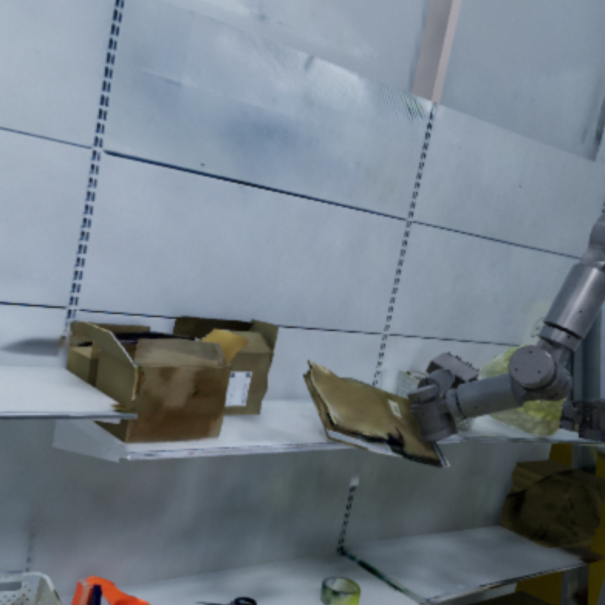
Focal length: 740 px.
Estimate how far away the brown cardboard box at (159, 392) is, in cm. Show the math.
Actual size: about 20.4 cm
Opposite edges: (157, 442), (163, 332)
Size in the image = sqrt((163 - 157)^2 + (442 - 332)^2) = 110 px
Distance from the camera = focal length * actual size / size in the image = 740 * 20.4 / 110 = 137.2 cm
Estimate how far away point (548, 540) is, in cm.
235.5
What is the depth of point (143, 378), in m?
1.246
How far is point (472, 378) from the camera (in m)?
1.725
